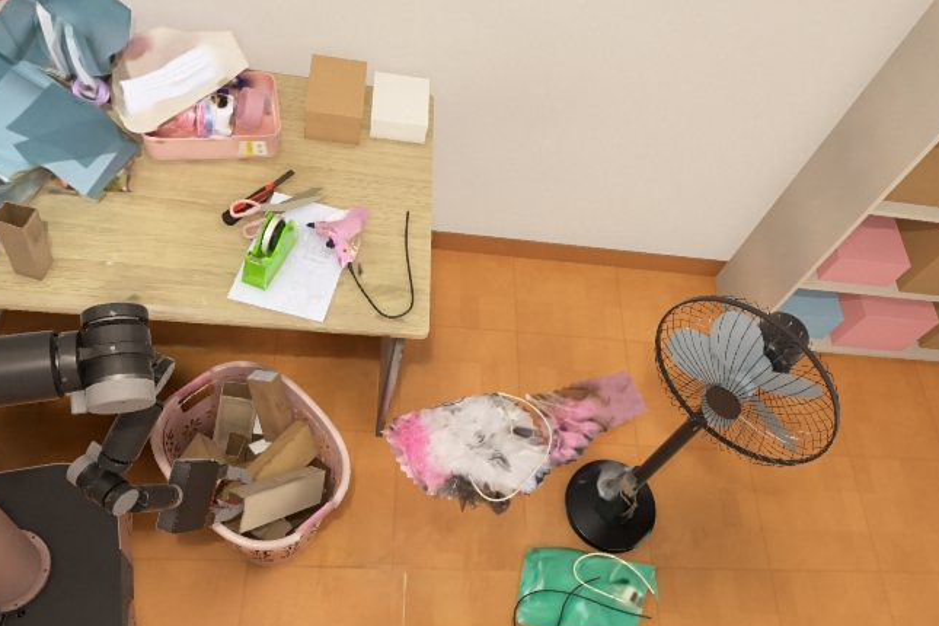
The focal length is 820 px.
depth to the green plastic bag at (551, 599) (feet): 8
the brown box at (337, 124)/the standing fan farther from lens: standing fan
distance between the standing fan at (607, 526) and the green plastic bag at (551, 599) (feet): 1
